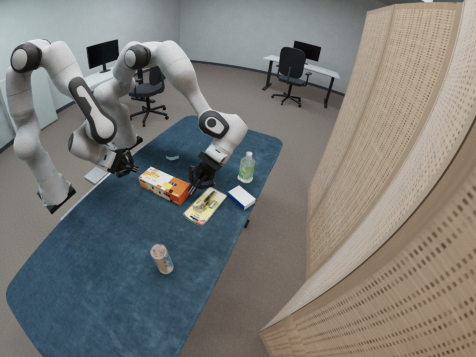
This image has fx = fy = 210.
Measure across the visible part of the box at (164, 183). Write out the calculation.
Actual size ≈ 10.0 cm
Edge pixels: (159, 195), (169, 174)
Apparent size = sqrt((169 - 159)^2 + (195 - 174)^2) = 23 px
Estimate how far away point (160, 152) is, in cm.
106.2
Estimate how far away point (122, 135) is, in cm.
98.3
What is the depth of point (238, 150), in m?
1.142
